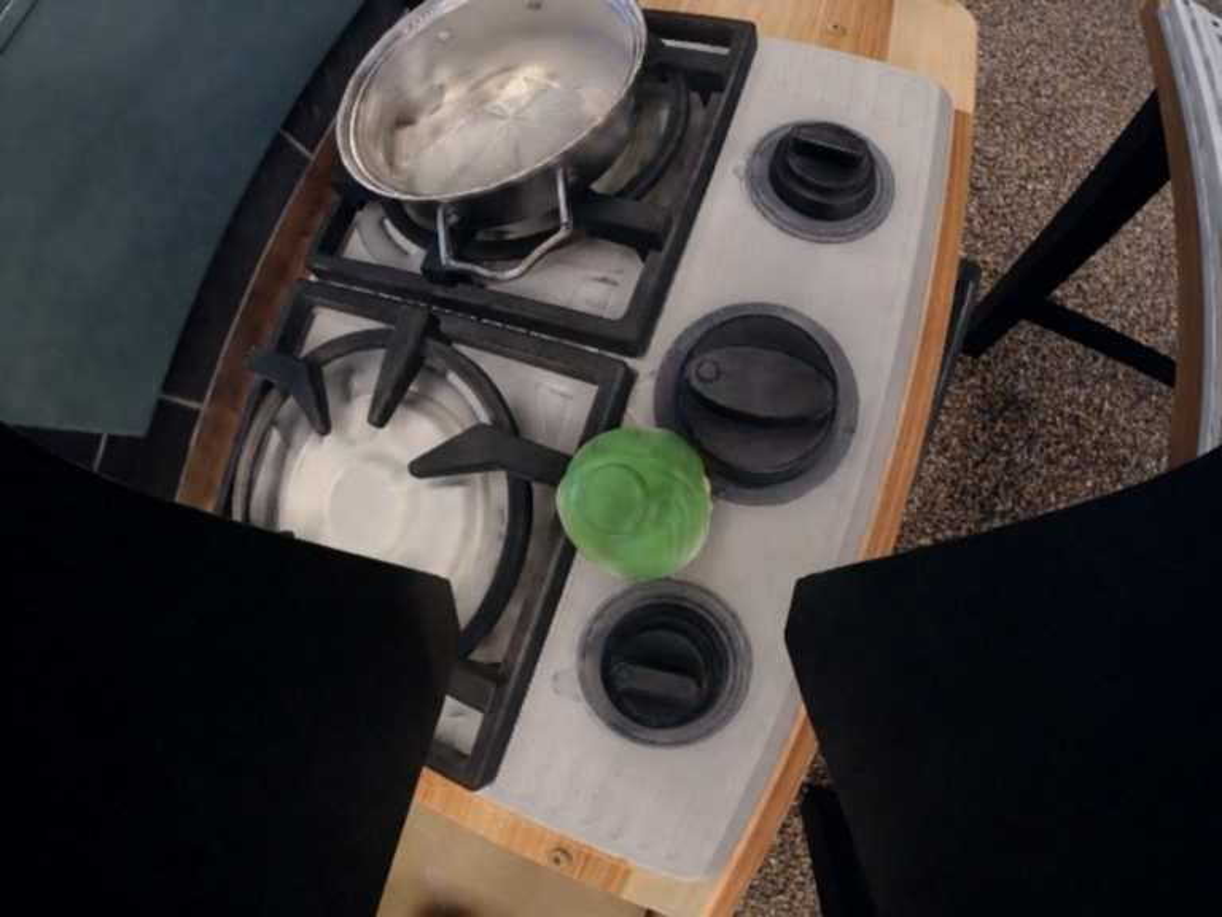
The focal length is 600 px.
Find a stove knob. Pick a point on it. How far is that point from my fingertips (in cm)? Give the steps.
Where the fingertips would meet: at (623, 609), depth ≈ 8.3 cm
Stove knob: at (657, 682), depth ≈ 13.9 cm
Forward = object depth - fingertip depth = 13.9 - 8.3 = 5.6 cm
Right of the fingertips ≈ 1.0 cm
Down from the fingertips ≈ 3.3 cm
Total distance = √(forward² + right² + down²) = √(5.6² + 1.0² + 3.3²) = 6.6 cm
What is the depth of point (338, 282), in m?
0.204
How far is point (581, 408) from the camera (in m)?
0.177
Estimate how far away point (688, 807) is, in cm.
15.3
